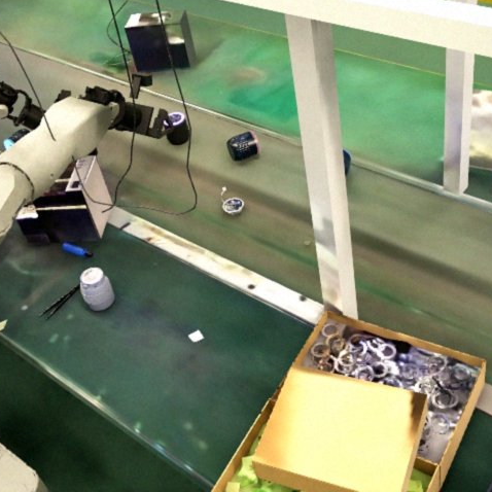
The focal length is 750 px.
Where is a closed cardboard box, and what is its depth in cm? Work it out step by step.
Position in the image: (328, 428)
Edges: (268, 421), (416, 454)
Span in the image = sqrt((416 - 268)**2 + (454 - 421)**2) = 152 px
Real span ~ 21.2 cm
Depth = focal length * real span / span in the image = 750 * 21.2 / 152 = 104.6 cm
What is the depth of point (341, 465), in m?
1.03
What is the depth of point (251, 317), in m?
1.42
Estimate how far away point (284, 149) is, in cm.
178.3
